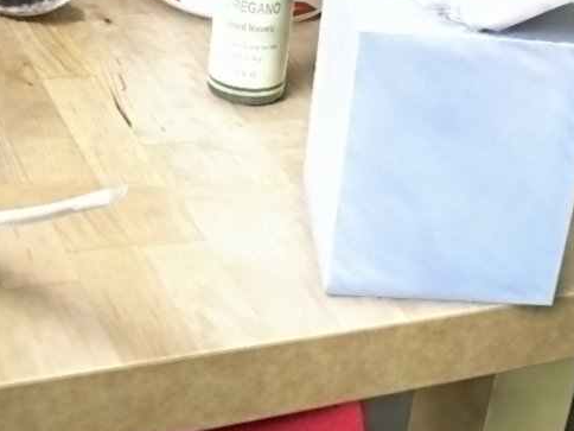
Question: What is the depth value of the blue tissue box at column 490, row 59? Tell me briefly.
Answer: Somewhere near 585 millimetres.

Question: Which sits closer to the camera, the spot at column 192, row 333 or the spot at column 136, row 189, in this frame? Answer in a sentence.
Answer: I'd say the spot at column 192, row 333.

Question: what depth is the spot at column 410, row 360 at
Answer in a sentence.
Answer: I'd estimate 641 millimetres.

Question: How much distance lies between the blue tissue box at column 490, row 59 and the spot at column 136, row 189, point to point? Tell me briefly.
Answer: approx 215 millimetres

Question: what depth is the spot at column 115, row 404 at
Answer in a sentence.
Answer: I'd estimate 585 millimetres.

